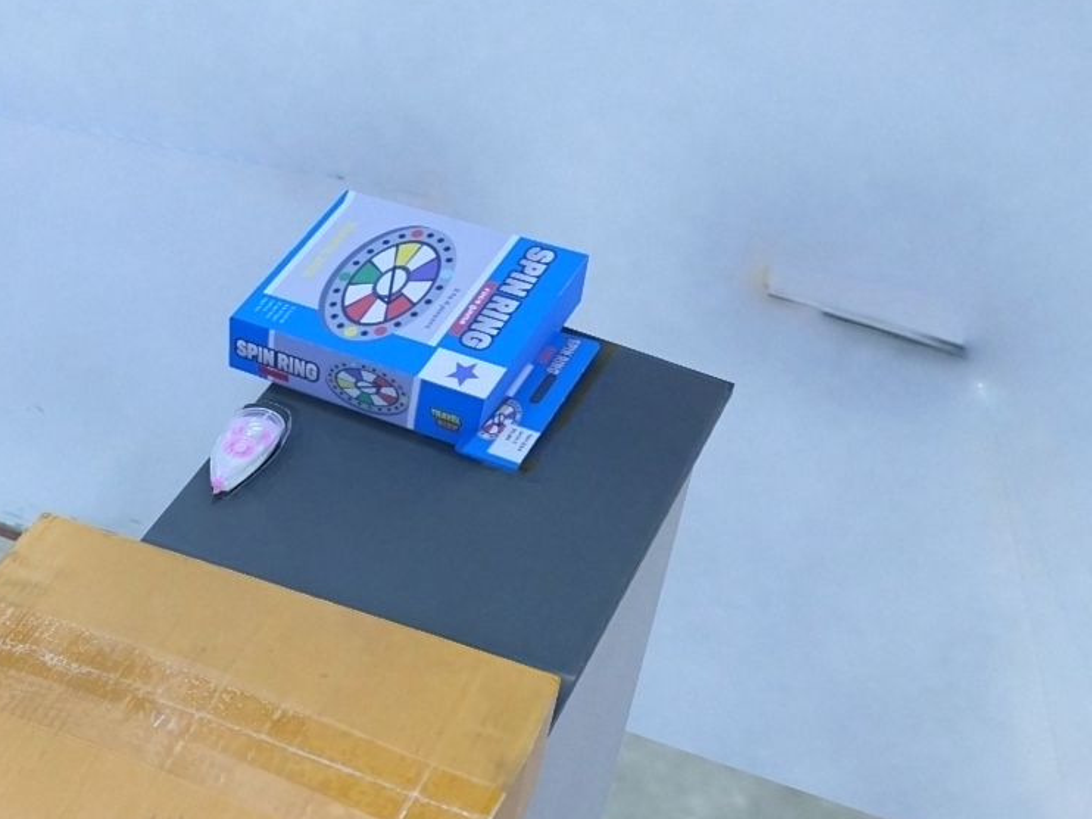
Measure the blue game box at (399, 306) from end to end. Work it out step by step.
Actual size ~ 25.2 cm
Edge pixels: (279, 262), (581, 374)
Size in the image = sqrt((581 - 279)**2 + (374 - 262)**2) = 322 px
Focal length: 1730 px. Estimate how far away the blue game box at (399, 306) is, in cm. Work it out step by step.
Distance from the camera = focal length * actual size / size in the image = 1730 * 25.2 / 322 = 135.4 cm
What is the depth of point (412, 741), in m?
1.017
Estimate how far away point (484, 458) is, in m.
1.250
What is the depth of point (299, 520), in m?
1.220
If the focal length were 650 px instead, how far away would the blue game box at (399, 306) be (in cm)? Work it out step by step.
Distance from the camera = focal length * actual size / size in the image = 650 * 25.2 / 322 = 50.9 cm
